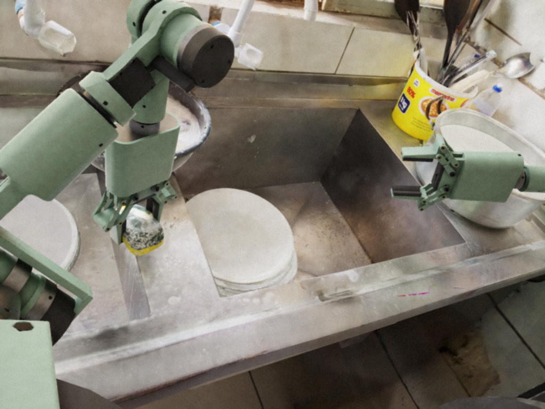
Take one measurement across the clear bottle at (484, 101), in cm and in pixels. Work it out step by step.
Real span ≈ 6.3 cm
Edges: (476, 96), (496, 109)
Span in the image = sqrt((496 - 476)^2 + (109 - 96)^2) = 24 px
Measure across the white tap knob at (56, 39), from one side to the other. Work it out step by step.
Real span ≈ 4.2 cm
Edges: (51, 50), (63, 27)
Span in the image = sqrt((63 - 51)^2 + (50 - 27)^2) = 26 px
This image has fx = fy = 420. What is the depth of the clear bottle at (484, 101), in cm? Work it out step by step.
Depth = focal length * real span / span in the image = 420 * 6.3 / 24 = 110.2 cm
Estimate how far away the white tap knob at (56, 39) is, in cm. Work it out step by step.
Depth = focal length * real span / span in the image = 420 * 4.2 / 26 = 67.8 cm
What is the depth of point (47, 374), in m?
0.103
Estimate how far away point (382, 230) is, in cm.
119.5
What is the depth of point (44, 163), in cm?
37.3
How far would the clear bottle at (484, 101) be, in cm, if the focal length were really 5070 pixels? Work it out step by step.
Depth = focal length * real span / span in the image = 5070 * 6.3 / 24 = 1330.9 cm
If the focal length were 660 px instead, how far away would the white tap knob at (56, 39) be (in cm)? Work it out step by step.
Depth = focal length * real span / span in the image = 660 * 4.2 / 26 = 106.6 cm
